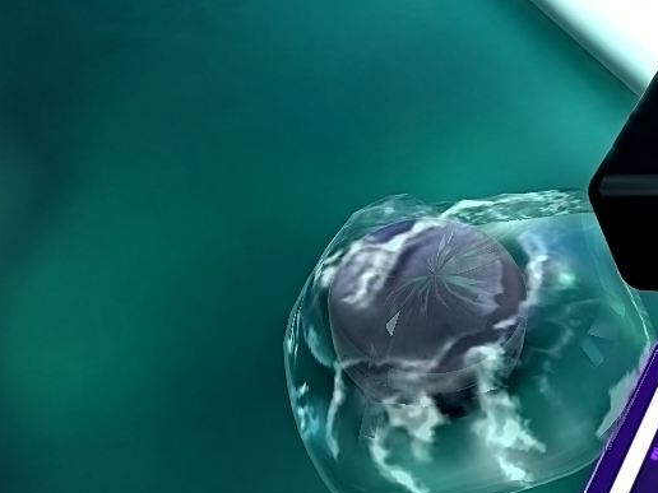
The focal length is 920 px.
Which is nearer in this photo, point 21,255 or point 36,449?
point 36,449

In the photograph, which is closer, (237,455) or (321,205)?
(237,455)

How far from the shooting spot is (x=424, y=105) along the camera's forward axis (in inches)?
13.08

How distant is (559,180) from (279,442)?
0.129m

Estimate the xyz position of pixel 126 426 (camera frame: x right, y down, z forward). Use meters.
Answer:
(-0.057, 0.050, 0.259)

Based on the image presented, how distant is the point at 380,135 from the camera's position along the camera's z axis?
1.063 ft

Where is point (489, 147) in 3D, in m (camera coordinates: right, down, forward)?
(0.055, -0.034, 0.316)

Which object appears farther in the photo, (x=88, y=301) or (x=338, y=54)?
(x=338, y=54)

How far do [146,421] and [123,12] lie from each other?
0.632ft

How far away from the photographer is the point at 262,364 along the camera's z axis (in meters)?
0.268

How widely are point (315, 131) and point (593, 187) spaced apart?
20.3 cm

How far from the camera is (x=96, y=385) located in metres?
0.268

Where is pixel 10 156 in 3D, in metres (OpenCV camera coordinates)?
(-0.113, -0.032, 0.332)

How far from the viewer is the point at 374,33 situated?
14.18 inches

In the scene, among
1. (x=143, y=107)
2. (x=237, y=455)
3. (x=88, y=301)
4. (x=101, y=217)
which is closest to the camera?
(x=237, y=455)

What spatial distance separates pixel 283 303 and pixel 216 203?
0.049 metres

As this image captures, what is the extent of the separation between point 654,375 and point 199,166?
0.171 m

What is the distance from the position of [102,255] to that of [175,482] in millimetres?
86

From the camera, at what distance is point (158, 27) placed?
14.69 inches

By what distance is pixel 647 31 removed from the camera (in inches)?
12.31

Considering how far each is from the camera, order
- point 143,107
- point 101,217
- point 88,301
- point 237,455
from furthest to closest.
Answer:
1. point 143,107
2. point 101,217
3. point 88,301
4. point 237,455

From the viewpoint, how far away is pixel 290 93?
34.2 cm

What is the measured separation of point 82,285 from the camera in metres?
0.292
